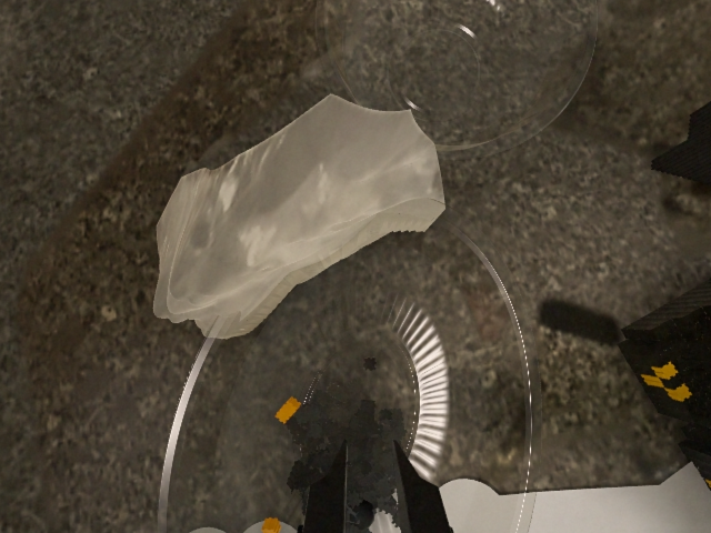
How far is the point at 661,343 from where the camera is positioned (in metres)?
0.204

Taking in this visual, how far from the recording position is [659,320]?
0.212m

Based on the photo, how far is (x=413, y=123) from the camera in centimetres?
16.0

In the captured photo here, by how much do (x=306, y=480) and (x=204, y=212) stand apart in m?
0.159

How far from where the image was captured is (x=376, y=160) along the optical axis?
0.151 meters

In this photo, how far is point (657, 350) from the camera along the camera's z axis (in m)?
0.204

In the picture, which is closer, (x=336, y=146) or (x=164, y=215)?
(x=336, y=146)

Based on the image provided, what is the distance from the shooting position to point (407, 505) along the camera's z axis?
0.114 meters

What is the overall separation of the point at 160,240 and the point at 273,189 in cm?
11.9

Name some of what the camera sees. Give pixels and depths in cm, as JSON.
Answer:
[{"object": "crumpled bag", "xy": [376, 162], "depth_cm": 15.1}]

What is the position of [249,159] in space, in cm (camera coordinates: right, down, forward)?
(-5.2, -5.2, 17.4)

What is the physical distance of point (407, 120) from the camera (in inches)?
6.24

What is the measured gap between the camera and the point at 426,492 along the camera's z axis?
4.70 inches

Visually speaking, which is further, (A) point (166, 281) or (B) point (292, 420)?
(B) point (292, 420)

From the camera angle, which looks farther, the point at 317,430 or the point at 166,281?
the point at 317,430

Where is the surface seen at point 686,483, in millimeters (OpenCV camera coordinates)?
(198, 130, 212)

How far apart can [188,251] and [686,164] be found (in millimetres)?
303

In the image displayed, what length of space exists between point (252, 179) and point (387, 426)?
0.159 meters
